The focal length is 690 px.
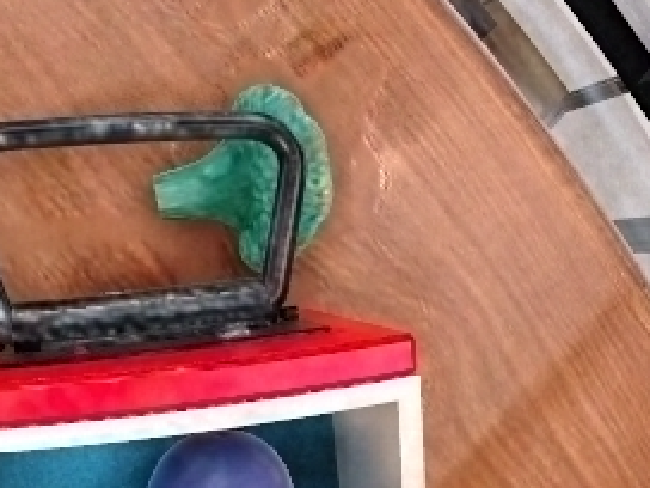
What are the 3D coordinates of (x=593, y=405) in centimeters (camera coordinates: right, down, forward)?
(11.5, 6.6, 27.1)

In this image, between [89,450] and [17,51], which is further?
[17,51]

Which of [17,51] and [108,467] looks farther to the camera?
[17,51]

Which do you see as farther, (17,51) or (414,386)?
(17,51)

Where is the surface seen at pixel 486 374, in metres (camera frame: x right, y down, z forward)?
(0.062, 0.048, 0.255)

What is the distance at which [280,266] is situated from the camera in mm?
184

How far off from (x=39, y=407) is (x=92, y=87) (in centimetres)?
12.2

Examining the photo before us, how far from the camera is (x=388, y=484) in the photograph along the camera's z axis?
15.9cm

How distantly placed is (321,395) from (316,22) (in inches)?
5.65

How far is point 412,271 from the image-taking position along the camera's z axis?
0.245 meters

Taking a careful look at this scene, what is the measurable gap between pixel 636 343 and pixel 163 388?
22.3 cm

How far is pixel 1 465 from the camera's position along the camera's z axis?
159 mm

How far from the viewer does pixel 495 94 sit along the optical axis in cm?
25.9

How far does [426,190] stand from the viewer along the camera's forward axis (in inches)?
9.77

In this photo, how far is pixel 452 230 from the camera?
0.251m

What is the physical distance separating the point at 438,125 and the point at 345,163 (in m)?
0.040

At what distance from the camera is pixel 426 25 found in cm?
25.1
